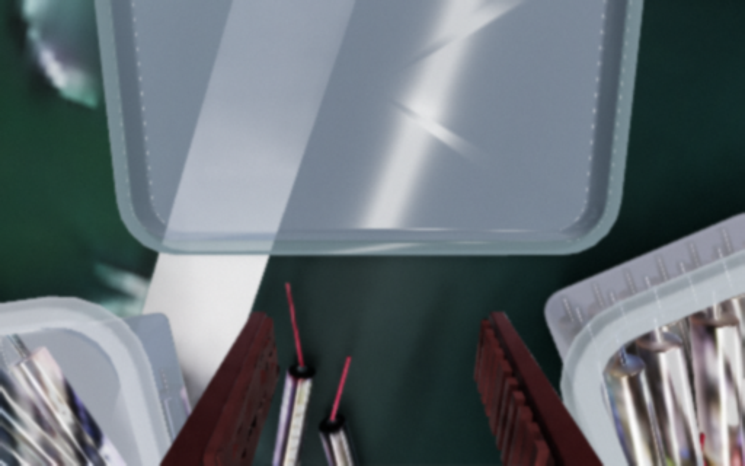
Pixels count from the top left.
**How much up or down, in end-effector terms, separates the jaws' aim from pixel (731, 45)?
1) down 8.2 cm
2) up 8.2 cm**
2

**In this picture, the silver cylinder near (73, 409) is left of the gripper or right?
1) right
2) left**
2

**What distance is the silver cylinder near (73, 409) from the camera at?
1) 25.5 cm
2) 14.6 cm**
2

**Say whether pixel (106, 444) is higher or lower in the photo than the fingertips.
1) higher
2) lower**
2

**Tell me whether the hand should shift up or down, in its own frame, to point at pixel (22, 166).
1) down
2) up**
2

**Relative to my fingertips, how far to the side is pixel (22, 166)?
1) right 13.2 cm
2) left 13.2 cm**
2

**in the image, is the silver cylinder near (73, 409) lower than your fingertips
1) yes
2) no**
1

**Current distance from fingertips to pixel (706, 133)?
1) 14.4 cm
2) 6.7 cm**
1

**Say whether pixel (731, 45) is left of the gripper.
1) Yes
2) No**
2

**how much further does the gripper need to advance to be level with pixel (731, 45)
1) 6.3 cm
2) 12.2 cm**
1

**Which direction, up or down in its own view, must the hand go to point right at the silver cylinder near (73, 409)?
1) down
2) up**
1

